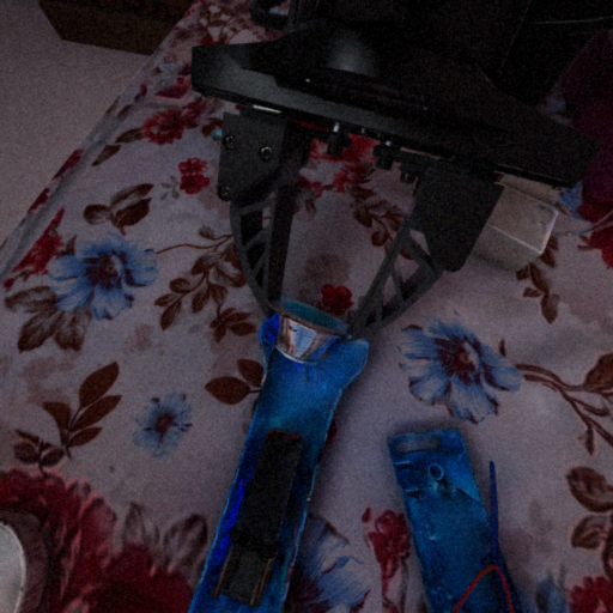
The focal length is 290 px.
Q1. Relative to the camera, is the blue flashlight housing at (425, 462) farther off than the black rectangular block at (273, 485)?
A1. Yes

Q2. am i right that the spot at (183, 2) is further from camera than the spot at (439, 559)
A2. Yes

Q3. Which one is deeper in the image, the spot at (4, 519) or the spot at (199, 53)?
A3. The spot at (4, 519)

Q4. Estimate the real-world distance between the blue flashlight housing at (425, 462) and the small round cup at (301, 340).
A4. 3.7 in

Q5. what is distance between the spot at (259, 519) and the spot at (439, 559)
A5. 3.7 in

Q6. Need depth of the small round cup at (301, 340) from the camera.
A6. 5.9 in

